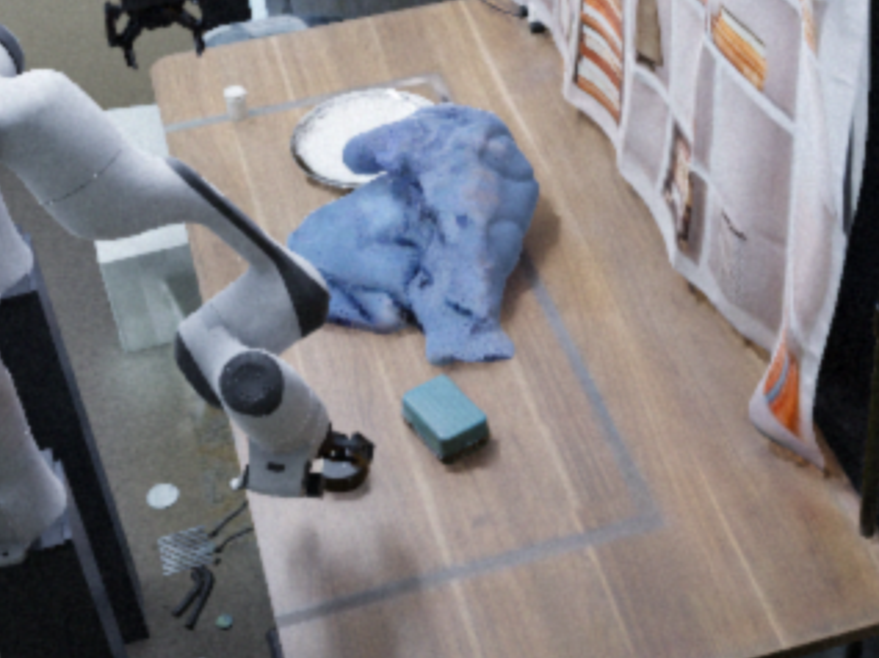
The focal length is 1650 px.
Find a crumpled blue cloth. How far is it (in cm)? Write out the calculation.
Position in the image: (380, 244)
Opposite edges: (310, 213), (522, 247)
Apparent size = √((522 − 310)² + (247 − 213)²) = 215 px
Physical size ≈ 32.6 cm
Distance from the camera = focal length × physical size ÷ apparent size = 1650 × 32.6 ÷ 215 = 250.2 cm
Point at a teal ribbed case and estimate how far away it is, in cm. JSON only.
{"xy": [449, 435], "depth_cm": 211.9}
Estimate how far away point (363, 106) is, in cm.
273.1
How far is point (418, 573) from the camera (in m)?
2.021
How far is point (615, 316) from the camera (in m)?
2.337
